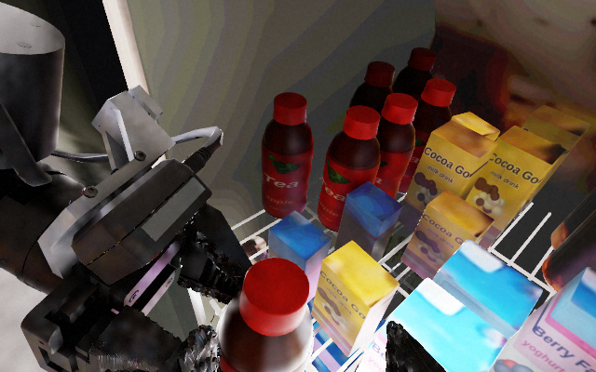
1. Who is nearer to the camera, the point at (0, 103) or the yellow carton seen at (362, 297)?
It's the point at (0, 103).
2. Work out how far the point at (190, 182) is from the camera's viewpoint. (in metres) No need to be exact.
It's roughly 0.13 m from the lens.
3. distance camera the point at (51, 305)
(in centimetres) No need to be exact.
Maybe 14 cm.
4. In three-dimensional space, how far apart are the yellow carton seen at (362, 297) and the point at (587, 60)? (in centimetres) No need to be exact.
31 cm or so.
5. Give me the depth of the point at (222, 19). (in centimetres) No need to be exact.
That's 24 cm.
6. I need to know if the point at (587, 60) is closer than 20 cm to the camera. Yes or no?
No
